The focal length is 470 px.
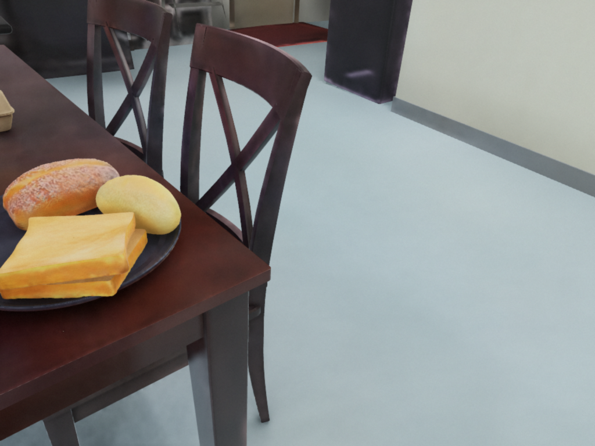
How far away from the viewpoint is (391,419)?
4.085ft

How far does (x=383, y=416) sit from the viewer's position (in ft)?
4.110

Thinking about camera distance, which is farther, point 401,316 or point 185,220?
point 401,316

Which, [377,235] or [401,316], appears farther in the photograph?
[377,235]

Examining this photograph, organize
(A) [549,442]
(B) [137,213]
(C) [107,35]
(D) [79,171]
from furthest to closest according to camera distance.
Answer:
(C) [107,35] > (A) [549,442] > (D) [79,171] > (B) [137,213]

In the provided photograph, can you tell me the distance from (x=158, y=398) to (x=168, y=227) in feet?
2.863

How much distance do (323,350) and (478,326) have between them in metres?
0.542

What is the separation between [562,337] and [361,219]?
0.887 metres

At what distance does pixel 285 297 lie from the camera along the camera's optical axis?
162.1 centimetres

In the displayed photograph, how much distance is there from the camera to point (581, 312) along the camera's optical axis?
5.406ft

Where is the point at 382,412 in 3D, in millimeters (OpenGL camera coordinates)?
(228, -512, -1261)

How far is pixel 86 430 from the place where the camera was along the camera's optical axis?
3.830 ft

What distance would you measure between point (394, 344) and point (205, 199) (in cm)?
77.8

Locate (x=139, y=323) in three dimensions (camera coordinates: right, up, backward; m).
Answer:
(-0.156, -0.099, -0.463)

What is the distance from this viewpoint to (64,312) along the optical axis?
0.468m

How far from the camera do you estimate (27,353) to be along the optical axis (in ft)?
1.386

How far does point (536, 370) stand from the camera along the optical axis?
1415 millimetres
